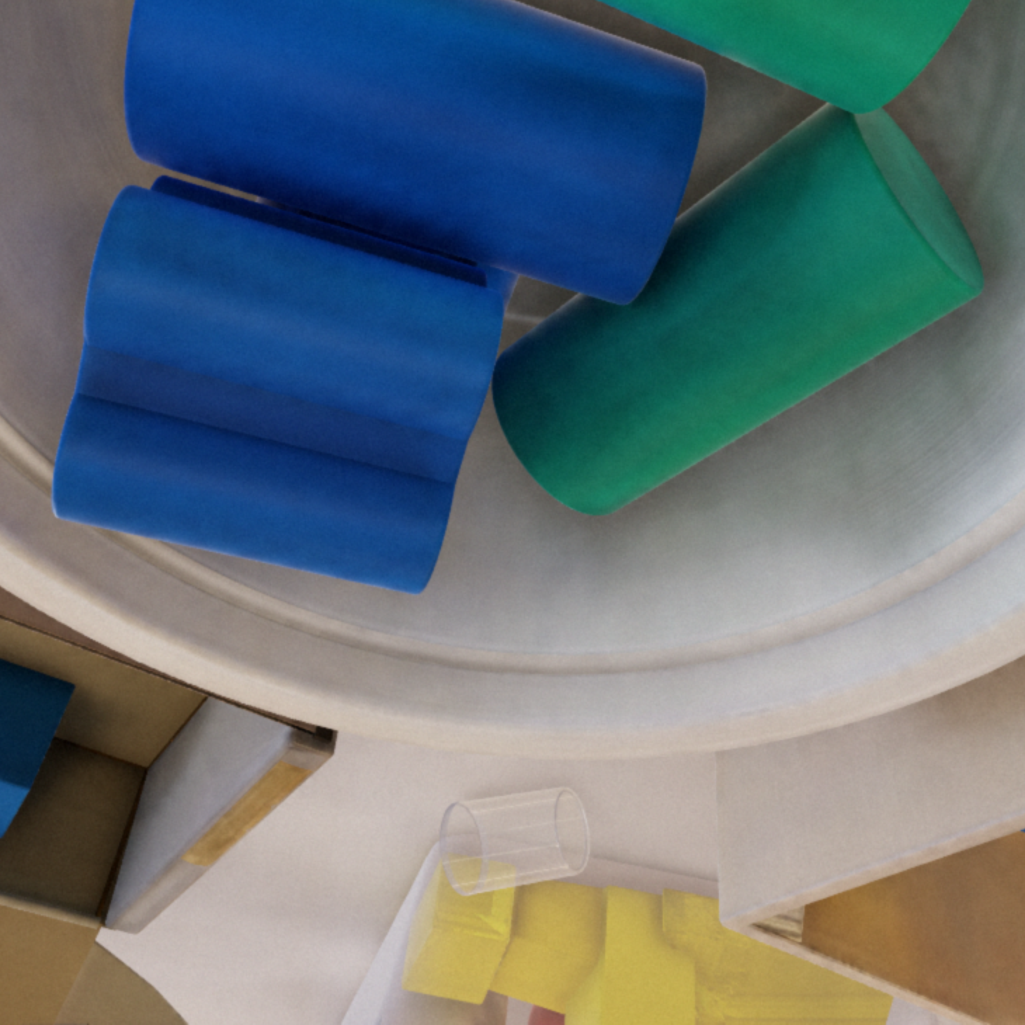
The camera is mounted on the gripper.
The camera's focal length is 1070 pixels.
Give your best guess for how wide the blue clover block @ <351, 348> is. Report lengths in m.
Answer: Approximately 0.039 meters.
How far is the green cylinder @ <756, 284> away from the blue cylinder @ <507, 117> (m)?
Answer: Approximately 0.035 meters.
